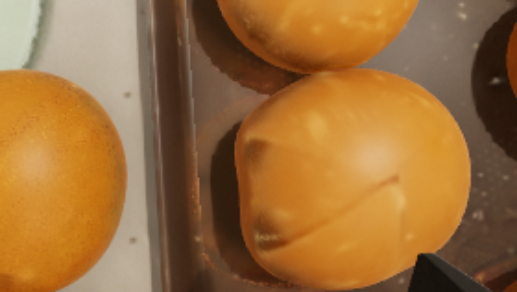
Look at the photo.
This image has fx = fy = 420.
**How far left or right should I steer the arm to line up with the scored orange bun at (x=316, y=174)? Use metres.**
right: 0.040 metres

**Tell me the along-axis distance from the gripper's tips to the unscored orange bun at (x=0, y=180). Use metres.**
roughly 0.063 metres

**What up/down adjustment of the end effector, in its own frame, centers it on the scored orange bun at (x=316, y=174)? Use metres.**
down: 0.020 metres

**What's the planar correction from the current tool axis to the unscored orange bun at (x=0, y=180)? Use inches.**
left: 3.0 inches, down: 0.8 inches

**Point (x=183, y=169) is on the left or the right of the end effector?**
left

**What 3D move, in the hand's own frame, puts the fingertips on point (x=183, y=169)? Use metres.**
left: 0.013 metres, down: 0.052 metres, forward: 0.112 metres

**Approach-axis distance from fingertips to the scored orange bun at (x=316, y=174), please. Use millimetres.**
roughly 64 millimetres

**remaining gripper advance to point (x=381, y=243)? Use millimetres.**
roughly 52 millimetres

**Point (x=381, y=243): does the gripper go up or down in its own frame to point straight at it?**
down

